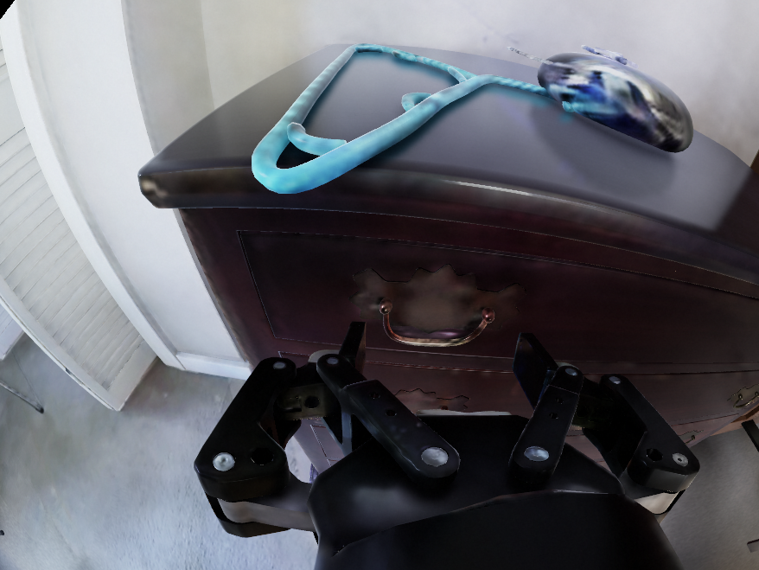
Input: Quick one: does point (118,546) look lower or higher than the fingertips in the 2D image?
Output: lower
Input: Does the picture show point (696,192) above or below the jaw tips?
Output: above
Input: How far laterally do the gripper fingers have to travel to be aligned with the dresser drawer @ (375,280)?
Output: 1.4 in left
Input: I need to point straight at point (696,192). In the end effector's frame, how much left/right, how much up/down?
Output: 7.6 in right / 3.7 in up
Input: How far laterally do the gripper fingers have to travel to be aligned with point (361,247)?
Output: 1.6 in left
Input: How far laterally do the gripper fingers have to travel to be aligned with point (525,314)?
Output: 2.2 in right
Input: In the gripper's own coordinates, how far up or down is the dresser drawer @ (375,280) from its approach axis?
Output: 1.0 in up
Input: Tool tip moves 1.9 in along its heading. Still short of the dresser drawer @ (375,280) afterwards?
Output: nope
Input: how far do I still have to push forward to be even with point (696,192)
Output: approx. 1.4 in
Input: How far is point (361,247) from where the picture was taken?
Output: approx. 6.7 in
